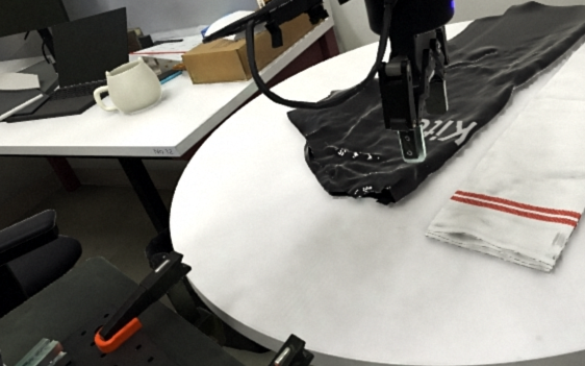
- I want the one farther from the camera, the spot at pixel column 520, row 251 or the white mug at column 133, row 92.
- The white mug at column 133, row 92.
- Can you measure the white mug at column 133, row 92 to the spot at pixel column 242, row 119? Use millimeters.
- 362 mm.
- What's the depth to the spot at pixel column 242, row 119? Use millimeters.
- 1016 mm.
